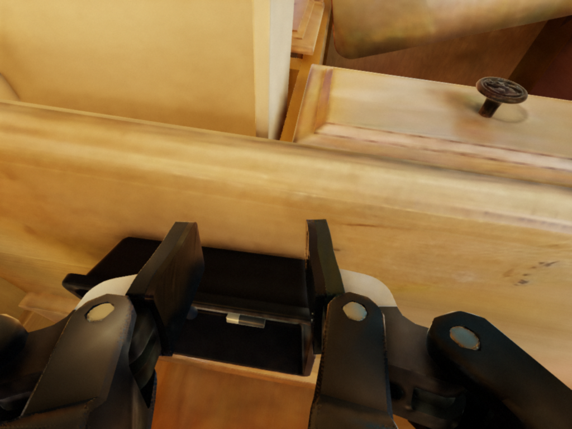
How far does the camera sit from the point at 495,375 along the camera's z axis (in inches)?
1.82

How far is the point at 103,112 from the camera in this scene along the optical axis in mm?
340

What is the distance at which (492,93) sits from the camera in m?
0.181

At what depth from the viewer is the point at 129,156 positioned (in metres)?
0.161

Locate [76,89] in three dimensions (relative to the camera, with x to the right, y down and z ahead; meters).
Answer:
(-0.234, -0.140, 0.320)

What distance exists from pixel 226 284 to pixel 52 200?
5.40 inches

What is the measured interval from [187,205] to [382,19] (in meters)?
0.379

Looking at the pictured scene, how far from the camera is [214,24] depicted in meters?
0.250

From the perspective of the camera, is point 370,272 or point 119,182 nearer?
point 119,182

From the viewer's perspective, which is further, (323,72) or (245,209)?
(323,72)

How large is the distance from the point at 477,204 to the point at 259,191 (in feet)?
0.383

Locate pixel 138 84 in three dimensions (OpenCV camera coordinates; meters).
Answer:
(-0.157, -0.139, 0.305)

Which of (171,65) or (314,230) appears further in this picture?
(171,65)

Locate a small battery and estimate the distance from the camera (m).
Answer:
[247, 320], 0.311 m

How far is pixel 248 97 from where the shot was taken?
30.0 cm

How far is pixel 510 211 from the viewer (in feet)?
0.494

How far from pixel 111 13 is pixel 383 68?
772mm

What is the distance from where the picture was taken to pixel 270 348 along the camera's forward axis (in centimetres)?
30.9
